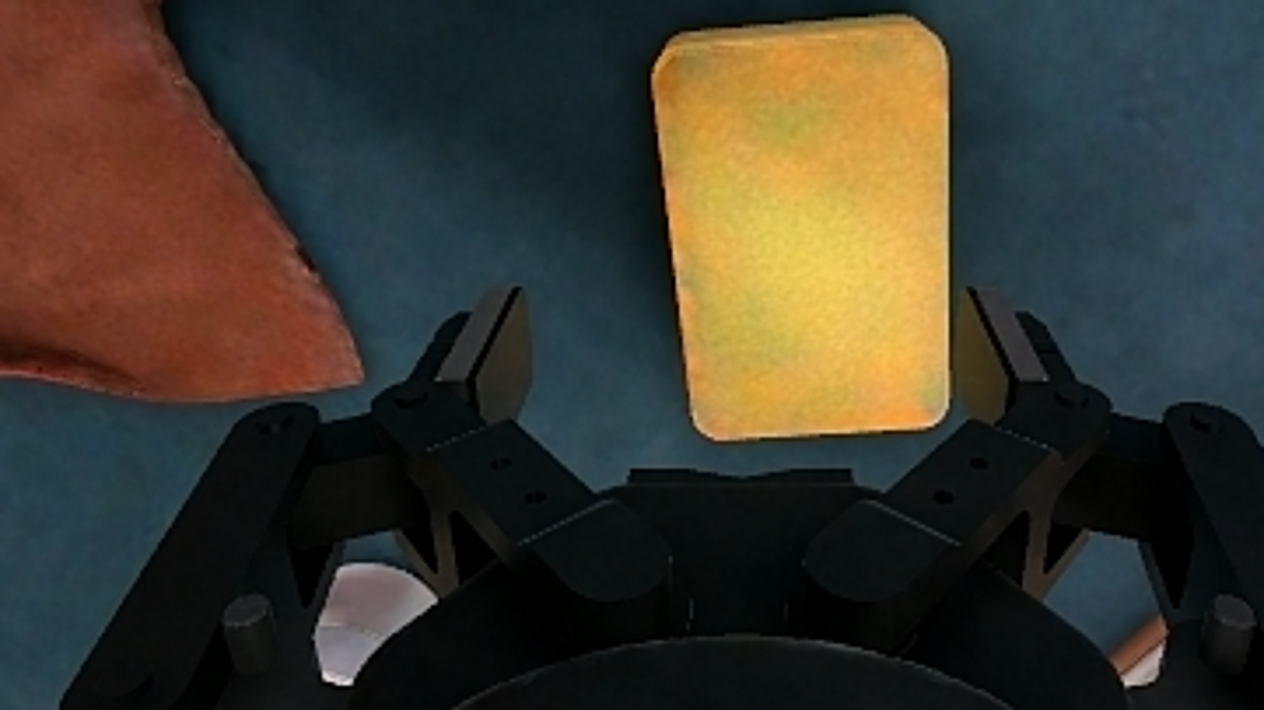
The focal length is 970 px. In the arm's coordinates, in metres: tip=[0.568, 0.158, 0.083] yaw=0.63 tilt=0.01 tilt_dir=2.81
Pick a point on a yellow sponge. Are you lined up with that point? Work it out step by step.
Yellow sponge: pixel (831, 295)
Where the gripper would land: (745, 230)
Error right in the picture ≈ 0.022 m
Error up in the picture ≈ -0.019 m
Picture right, in the arm's axes = (cos(yaw), sin(yaw)) = (cos(0.63), sin(0.63)) = (0.808, 0.589)
Picture up, in the arm's axes = (-sin(yaw), cos(yaw)) = (-0.589, 0.808)
Move = error right × picture right + error up × picture up = 0.022 × (0.808, 0.589) + (-0.019) × (-0.589, 0.808) = (0.029, -0.002) m
Goal = tip + move = (0.568, 0.158) + (0.029, -0.002) = (0.597, 0.156) m
Length of the move = √(0.029² + (-0.002)²) = 0.029 m
Lined up (within 0.02 m)? 0.029 ≥ 0.02, so no
